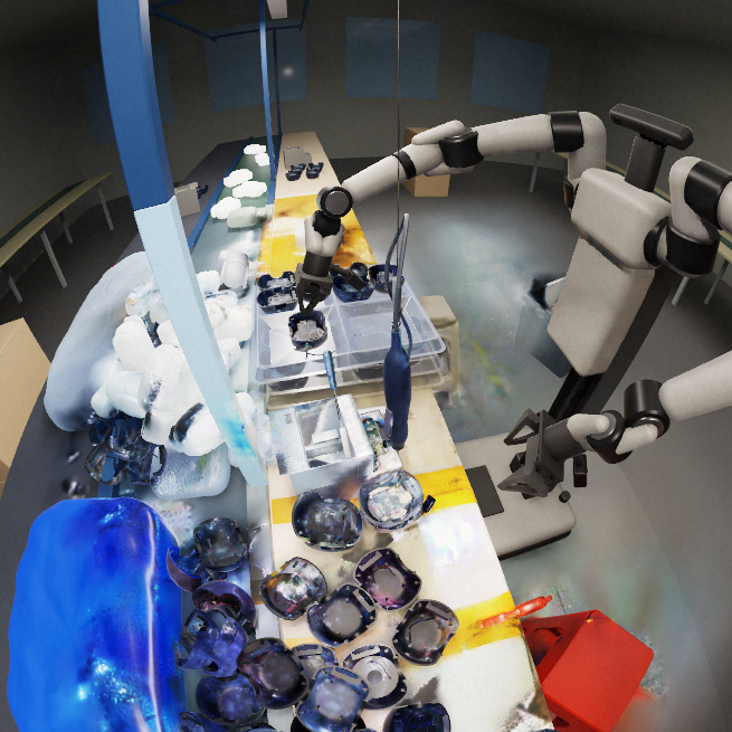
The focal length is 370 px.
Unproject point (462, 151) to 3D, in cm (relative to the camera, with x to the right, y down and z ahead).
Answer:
(18.3, -41.5, 61.3)

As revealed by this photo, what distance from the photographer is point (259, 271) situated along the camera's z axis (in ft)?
3.795

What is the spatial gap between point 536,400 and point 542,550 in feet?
2.636

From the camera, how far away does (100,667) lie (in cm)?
30.2

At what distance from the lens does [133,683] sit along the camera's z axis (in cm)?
30.1

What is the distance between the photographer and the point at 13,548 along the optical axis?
471 millimetres

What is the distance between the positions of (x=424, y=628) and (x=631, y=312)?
677 millimetres

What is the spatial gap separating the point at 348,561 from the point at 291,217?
1.445 m

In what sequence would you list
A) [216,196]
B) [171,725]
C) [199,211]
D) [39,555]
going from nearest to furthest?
[171,725], [39,555], [199,211], [216,196]

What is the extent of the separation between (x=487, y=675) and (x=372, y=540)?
30.0 cm

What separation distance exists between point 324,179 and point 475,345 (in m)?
1.331

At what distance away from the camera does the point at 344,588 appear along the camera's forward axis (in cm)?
48.7

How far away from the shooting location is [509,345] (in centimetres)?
206.9

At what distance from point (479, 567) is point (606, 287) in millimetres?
553

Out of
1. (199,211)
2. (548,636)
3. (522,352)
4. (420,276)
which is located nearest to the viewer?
(548,636)

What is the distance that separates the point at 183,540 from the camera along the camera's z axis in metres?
0.553

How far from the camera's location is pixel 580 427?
1.404 feet

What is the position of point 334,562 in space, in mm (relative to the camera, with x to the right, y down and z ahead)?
(-52, 320, 541)

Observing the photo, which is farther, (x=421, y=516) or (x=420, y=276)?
(x=420, y=276)

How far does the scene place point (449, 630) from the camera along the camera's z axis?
17.41 inches

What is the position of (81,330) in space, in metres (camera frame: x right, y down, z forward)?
(-0.800, -0.107, 0.818)

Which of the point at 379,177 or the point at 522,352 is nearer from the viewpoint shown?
the point at 379,177

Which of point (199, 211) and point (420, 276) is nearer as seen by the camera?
point (199, 211)
